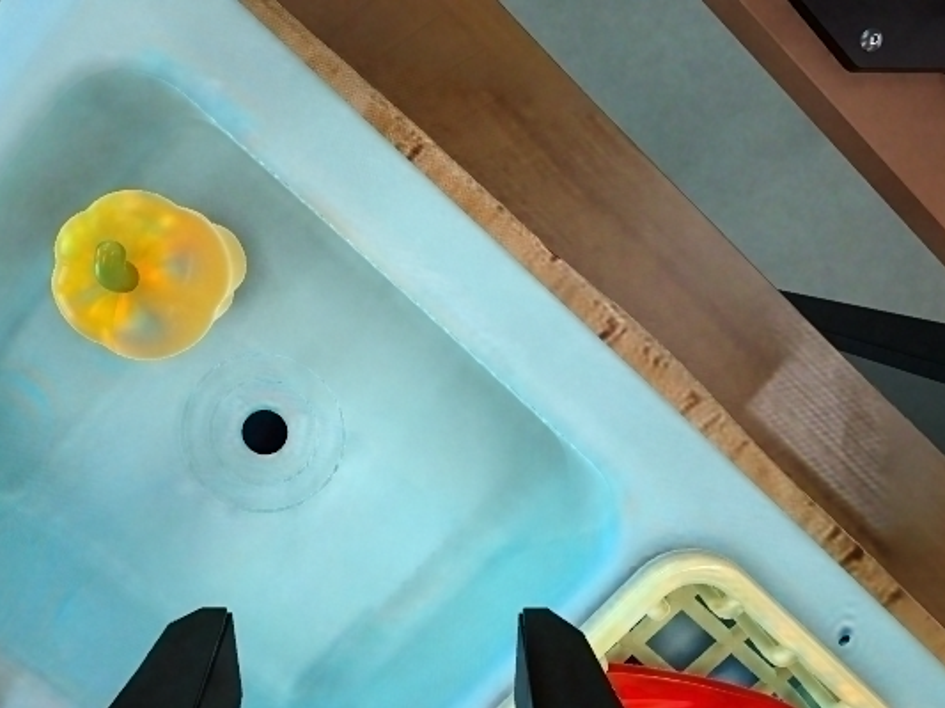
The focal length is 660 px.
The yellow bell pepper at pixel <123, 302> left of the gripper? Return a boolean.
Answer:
True
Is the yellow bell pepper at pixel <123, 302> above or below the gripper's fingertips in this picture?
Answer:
Above
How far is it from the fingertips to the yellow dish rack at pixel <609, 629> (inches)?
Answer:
3.7
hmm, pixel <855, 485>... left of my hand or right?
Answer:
right
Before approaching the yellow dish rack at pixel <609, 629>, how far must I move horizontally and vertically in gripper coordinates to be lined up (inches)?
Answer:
right: 2.5, down: 1.7
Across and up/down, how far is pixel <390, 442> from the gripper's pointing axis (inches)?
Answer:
left: 0.2, down: 0.7
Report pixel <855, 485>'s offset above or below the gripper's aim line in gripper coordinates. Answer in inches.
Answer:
down: 2.3
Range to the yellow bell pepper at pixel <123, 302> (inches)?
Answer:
7.0
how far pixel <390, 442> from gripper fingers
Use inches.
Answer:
4.9
